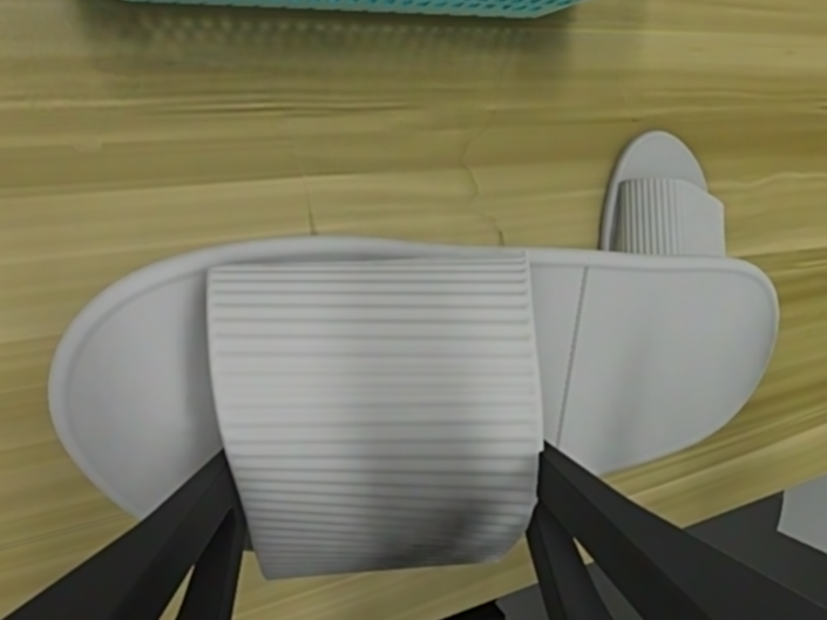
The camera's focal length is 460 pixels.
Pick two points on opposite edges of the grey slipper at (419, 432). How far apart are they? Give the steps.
Actual size: about 8.6 cm
Edges: (404, 240), (430, 567)
Size in the image = sqrt((430 - 404)^2 + (567 - 240)^2) = 328 px
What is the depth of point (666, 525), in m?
0.069
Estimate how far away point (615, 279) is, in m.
0.151
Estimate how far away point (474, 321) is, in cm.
10.0
